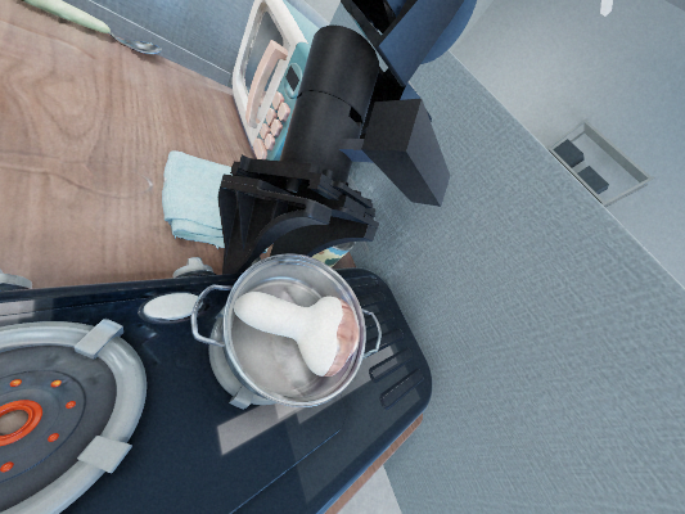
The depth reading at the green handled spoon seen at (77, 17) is 29.4 cm.
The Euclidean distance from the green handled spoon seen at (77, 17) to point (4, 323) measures 38.9 cm.
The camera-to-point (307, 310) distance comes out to 16.0 cm.
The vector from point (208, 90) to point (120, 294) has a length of 38.1 cm.
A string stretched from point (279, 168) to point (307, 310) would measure 10.0 cm.
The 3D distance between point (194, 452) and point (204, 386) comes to 3.1 cm.
